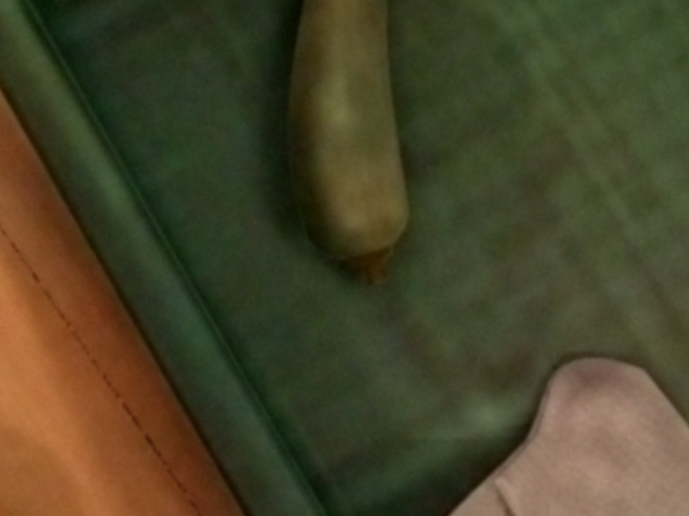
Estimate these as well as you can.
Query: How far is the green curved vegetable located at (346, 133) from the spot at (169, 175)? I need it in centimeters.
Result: 6.0
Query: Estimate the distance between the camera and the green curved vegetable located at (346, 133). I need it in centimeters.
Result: 28.9
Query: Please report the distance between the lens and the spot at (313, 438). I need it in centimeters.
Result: 30.5
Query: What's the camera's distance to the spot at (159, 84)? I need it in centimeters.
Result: 32.1
